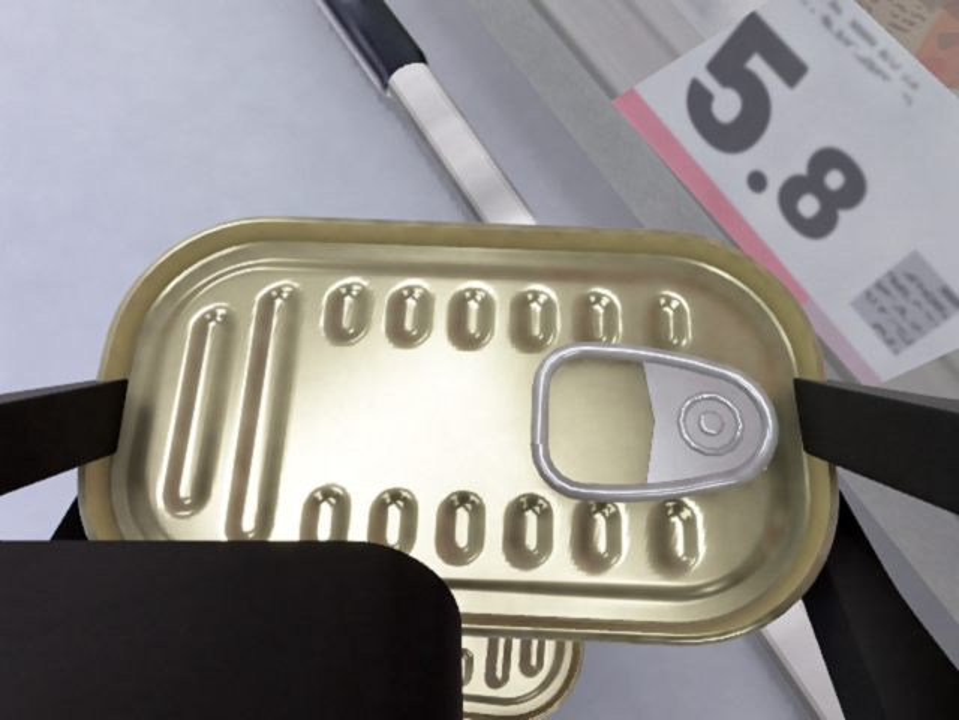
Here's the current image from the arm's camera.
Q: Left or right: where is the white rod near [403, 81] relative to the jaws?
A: left
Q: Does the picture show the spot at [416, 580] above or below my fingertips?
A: below
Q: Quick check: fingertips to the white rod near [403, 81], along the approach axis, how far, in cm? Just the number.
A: 23.8
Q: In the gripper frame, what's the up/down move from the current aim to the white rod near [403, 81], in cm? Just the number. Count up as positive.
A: +2.4
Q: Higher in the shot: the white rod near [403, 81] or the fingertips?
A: the white rod near [403, 81]
